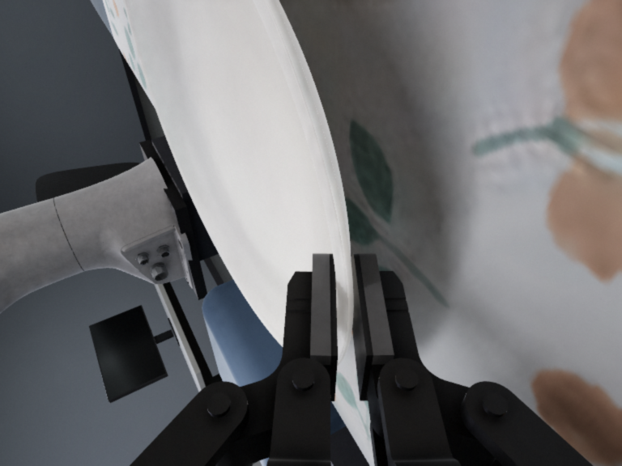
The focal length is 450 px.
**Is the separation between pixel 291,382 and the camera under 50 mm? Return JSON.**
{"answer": false}

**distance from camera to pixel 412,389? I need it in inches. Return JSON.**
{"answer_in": 3.9}

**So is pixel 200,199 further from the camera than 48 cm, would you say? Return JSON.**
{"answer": false}

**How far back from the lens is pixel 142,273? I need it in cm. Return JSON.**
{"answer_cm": 67.3}

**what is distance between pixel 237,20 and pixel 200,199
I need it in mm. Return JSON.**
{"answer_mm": 146}

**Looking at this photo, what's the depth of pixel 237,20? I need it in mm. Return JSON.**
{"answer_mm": 150}

